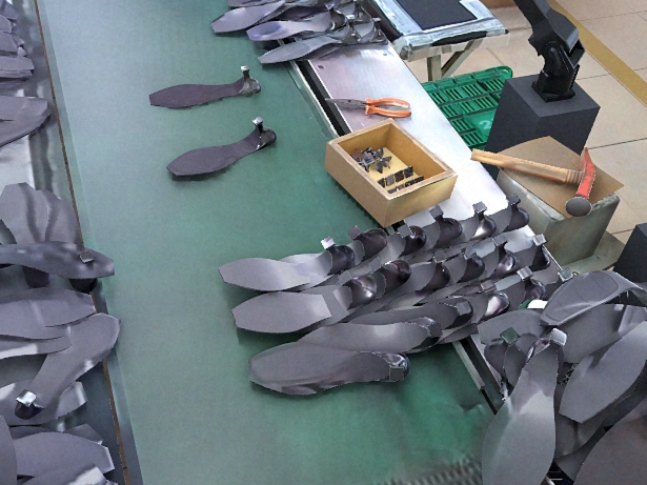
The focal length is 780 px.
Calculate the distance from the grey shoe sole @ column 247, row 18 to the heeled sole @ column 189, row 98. 31 cm.
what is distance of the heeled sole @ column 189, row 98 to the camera 159 cm.
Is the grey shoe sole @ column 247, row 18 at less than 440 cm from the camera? Yes.
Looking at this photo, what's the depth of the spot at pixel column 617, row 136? 299 cm.
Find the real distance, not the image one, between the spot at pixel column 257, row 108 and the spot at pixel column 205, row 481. 82 cm.
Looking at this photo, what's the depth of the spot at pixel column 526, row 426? 95 cm.
